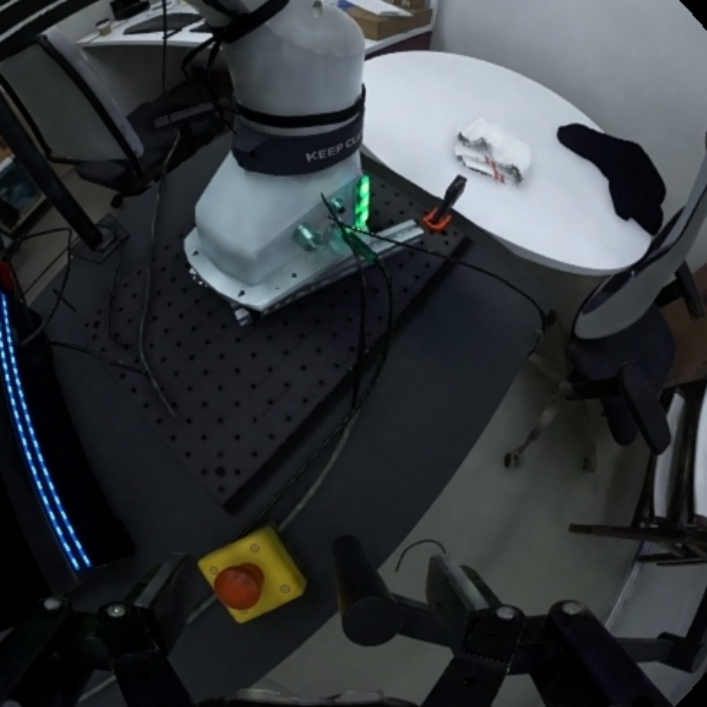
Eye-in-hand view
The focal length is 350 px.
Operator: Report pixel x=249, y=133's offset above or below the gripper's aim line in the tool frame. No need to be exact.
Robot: For the arm to point straight at pixel x=249, y=133, its up/down shift in the gripper's own frame is 27 cm up.
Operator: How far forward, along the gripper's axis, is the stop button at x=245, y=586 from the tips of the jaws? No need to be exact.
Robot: Around 11 cm to go.
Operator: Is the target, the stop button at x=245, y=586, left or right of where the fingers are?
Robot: From what I can see, left.
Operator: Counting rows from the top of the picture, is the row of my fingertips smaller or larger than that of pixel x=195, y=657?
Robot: The row number is smaller for the fingertips.
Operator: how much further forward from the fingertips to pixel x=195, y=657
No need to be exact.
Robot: 16 cm in the pointing direction.
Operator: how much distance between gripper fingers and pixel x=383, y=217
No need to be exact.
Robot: That's about 43 cm.
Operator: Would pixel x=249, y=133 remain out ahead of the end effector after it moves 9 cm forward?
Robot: Yep
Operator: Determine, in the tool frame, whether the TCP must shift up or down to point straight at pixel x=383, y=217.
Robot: In the end effector's frame, pointing straight at pixel x=383, y=217 requires the gripper to move up.
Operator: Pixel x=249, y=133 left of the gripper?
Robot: Yep
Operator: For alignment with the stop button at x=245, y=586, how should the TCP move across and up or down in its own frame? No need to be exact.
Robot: It's 5 cm to the left and 10 cm down in the gripper's frame.
